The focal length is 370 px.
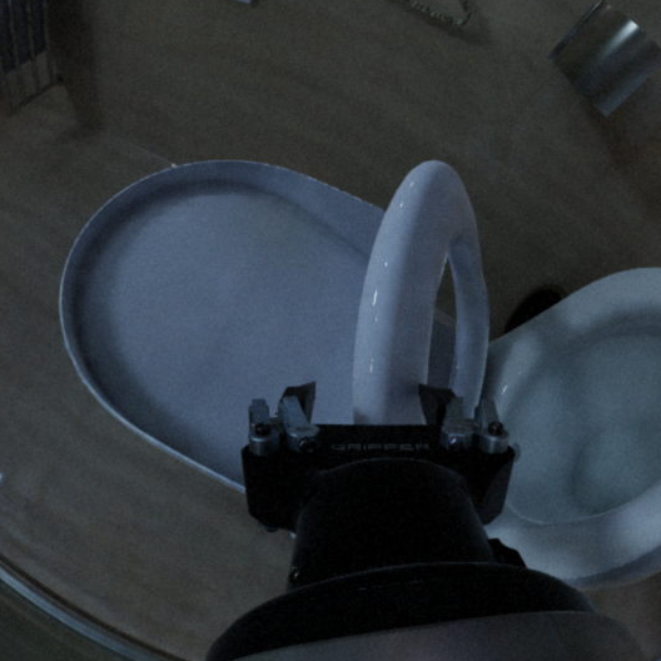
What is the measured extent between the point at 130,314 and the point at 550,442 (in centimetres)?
65.1

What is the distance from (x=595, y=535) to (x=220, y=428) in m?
0.411

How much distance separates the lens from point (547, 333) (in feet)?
1.526

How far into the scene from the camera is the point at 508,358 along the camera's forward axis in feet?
1.716

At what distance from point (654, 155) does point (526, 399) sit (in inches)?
20.24

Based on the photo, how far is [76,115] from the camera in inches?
34.91

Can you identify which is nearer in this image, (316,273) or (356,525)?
(356,525)

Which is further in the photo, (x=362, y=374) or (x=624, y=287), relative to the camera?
(x=624, y=287)

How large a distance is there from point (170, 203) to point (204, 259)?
10.8 centimetres

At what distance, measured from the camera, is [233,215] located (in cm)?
51.0

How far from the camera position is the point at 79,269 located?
1.303ft

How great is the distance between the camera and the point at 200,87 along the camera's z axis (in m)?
0.708

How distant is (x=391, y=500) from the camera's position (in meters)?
0.069

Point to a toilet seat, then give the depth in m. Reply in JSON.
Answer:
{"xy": [394, 306], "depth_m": 0.207}

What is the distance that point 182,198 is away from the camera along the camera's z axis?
490 millimetres

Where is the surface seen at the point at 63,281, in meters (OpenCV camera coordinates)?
(-0.313, -0.060, 0.355)

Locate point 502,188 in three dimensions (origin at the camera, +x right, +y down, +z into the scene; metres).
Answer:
(0.344, -0.291, 0.659)

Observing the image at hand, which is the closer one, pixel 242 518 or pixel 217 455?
pixel 217 455
